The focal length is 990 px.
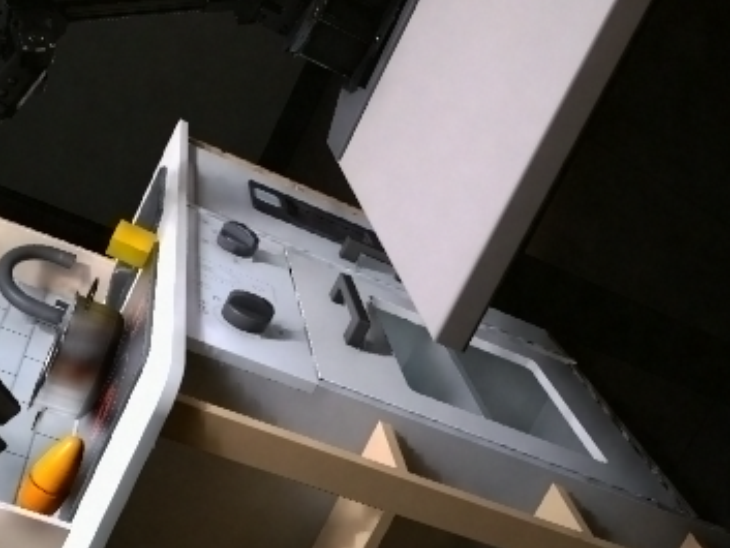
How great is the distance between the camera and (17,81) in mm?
861

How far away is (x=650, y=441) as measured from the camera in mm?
1084

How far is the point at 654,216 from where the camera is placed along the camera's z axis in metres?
1.230

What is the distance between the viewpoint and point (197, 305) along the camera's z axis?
2.686 ft

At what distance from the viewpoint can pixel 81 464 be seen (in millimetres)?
869

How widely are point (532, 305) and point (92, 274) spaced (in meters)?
0.838

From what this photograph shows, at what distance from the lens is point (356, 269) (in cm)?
112.5

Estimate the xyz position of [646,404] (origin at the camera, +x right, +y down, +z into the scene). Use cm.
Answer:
(31.4, 14.5, 111.3)

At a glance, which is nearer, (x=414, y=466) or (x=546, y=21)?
(x=546, y=21)

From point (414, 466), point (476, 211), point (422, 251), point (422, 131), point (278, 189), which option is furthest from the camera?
point (278, 189)

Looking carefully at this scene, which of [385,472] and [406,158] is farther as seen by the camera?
[406,158]

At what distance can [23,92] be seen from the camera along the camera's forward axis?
86.4 cm

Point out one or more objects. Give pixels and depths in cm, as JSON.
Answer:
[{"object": "oven door", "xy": [549, 406], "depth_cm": 104.2}, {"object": "silver pot", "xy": [83, 333], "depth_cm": 92.7}, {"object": "yellow block", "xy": [129, 242], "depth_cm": 101.3}, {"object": "carrot", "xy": [63, 474], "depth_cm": 84.3}]

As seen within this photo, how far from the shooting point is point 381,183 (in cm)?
83.2

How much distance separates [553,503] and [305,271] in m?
0.348

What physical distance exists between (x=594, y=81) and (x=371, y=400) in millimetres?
347

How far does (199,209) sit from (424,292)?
1.515 ft

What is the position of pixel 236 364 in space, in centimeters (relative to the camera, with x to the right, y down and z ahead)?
(-9.8, 6.9, 77.0)
